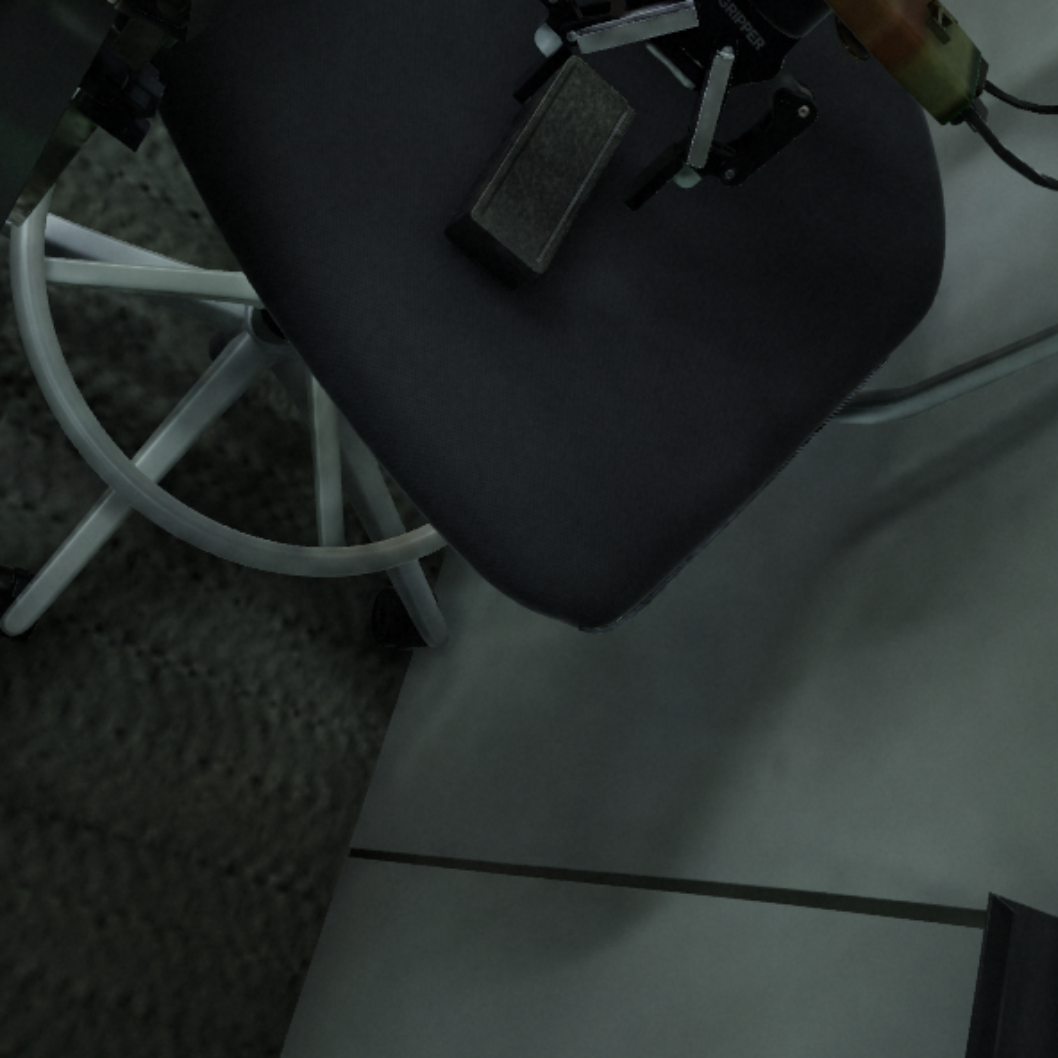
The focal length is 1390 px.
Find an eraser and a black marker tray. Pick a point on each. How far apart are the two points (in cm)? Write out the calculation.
Eraser: pixel (490, 224), depth: about 69.3 cm
Black marker tray: pixel (1032, 1023), depth: about 66.2 cm
Offset across the image: about 46.6 cm
Depth offset = 69.3 - 66.2 = 3.1 cm
Distance = sqrt(offset across the image^2 + depth offset^2) = sqrt(46.6^2 + 3.1^2) = 46.7 cm
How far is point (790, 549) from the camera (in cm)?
104.0
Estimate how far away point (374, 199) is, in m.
0.696
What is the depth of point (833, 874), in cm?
86.2
